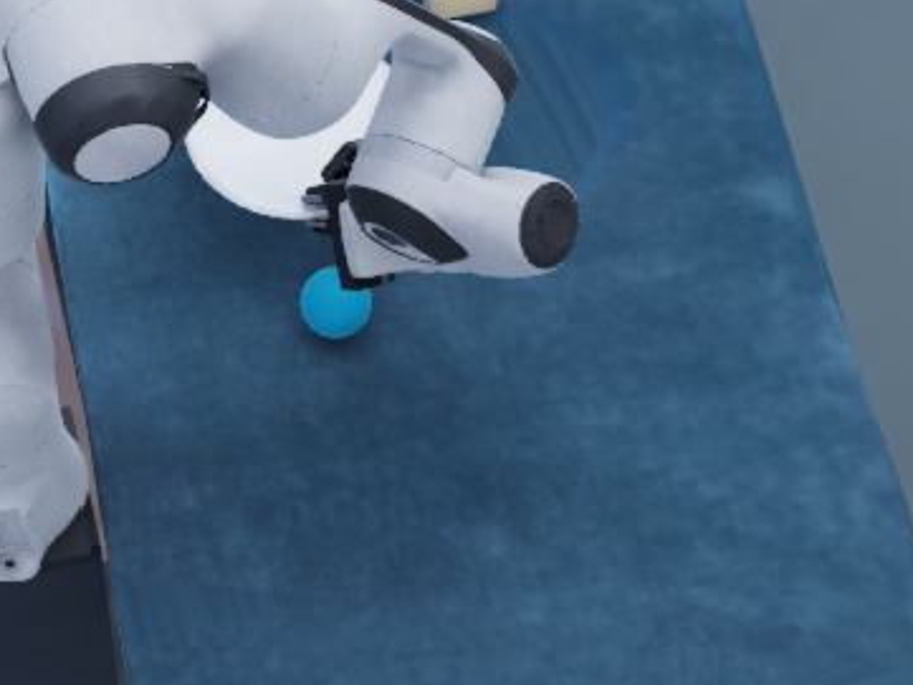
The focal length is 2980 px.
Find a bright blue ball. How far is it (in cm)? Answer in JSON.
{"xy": [340, 314], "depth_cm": 263.0}
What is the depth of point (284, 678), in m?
2.517
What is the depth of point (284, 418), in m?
2.639
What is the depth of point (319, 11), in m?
2.092
